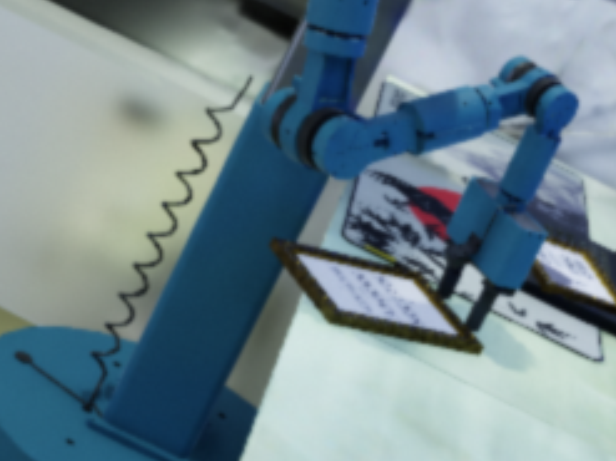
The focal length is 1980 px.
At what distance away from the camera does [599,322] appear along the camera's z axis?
280.5 centimetres

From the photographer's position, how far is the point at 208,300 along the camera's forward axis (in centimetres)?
286.9

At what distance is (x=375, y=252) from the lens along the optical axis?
8.765 ft

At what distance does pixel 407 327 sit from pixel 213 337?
1.682 ft

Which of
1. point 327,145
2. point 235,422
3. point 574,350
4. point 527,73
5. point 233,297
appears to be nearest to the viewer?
point 327,145

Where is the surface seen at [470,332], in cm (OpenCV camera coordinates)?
(20.8, 13.1, 253.3)

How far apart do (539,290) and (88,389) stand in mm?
728

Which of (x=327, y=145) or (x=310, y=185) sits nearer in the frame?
(x=327, y=145)

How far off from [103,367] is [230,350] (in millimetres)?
235

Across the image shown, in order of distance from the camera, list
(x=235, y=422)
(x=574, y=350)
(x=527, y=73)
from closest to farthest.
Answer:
(x=527, y=73)
(x=574, y=350)
(x=235, y=422)

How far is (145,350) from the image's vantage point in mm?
2906

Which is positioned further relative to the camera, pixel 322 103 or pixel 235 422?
pixel 235 422

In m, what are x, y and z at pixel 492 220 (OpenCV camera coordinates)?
(0.235, -0.013, 2.511)

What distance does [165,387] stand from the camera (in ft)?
9.579

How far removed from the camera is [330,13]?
2.343 meters

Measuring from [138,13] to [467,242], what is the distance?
1.339 m

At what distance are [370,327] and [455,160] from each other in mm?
887

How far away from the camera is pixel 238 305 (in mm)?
2866

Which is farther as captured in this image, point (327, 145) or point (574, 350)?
point (574, 350)

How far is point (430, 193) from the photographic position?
3.029 m

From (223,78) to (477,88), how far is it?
133.4cm

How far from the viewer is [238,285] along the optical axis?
2.857 meters

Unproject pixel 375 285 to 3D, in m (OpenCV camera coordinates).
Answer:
(0.087, 0.071, 2.545)
